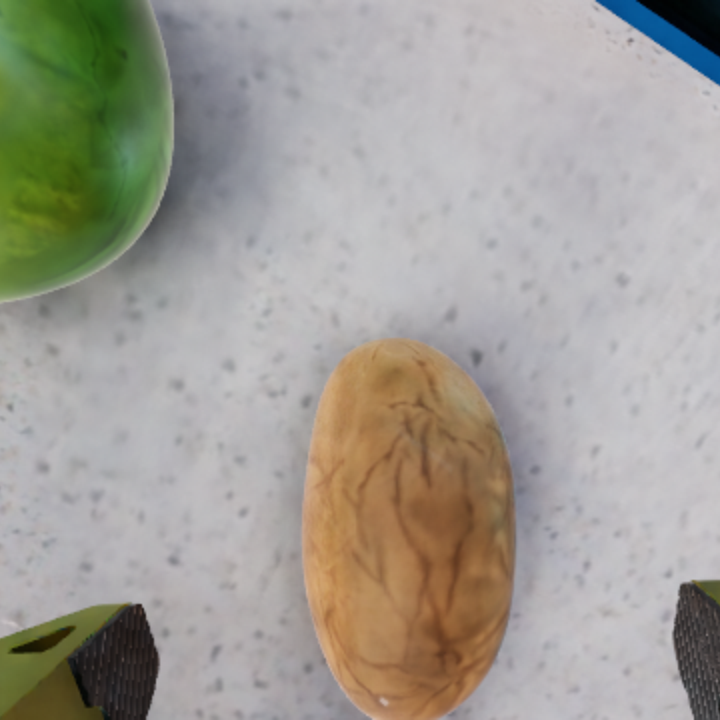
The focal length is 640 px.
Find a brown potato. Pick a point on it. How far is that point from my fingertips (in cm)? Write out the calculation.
Where the fingertips would meet: pixel (408, 621), depth: about 9.2 cm
Brown potato: pixel (415, 519), depth: about 13.5 cm
Forward = object depth - fingertip depth = 13.5 - 9.2 = 4.3 cm
Right of the fingertips: about 0.1 cm
Down from the fingertips: about -0.4 cm
Straight-line distance = sqrt(forward^2 + right^2 + down^2) = sqrt(4.3^2 + 0.1^2 + (-0.4)^2) = 4.3 cm
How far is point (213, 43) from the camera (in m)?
0.185
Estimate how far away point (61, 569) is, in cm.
16.9
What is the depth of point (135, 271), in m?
0.177
